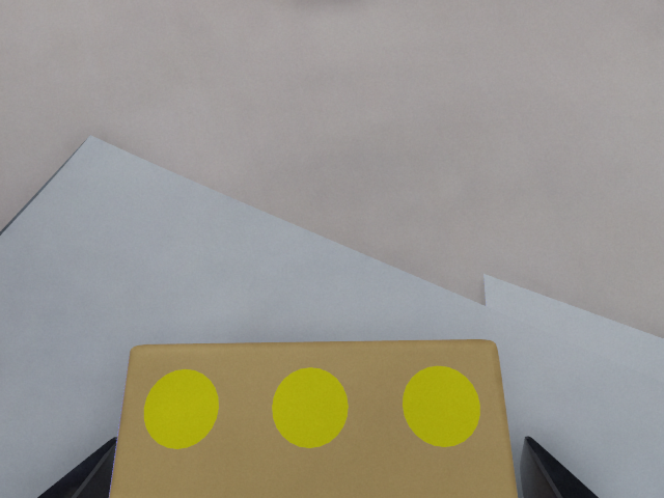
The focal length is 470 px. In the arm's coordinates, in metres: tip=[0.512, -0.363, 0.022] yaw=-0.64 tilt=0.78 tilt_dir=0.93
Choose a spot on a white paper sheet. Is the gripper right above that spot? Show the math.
White paper sheet: pixel (641, 358)
Where the gripper would land: (321, 463)
Gap right in the picture ≈ 0.085 m
Gap up in the picture ≈ 0.025 m
Picture right, in the arm's axes = (cos(yaw), sin(yaw)) = (cos(-0.64), sin(-0.64)) = (0.802, -0.597)
Picture up, in the arm's axes = (-sin(yaw), cos(yaw)) = (0.597, 0.802)
Move = gap right * picture right + gap up * picture up = 0.085 * (0.802, -0.597) + 0.025 * (0.597, 0.802) = (0.083, -0.031) m
Target = tip + move = (0.512, -0.363) + (0.083, -0.031) = (0.595, -0.394) m
Distance to move = sqrt(0.083^2 + (-0.031)^2) = 0.089 m
Lined up (within 0.02 m)? 0.089 >= 0.02, so no
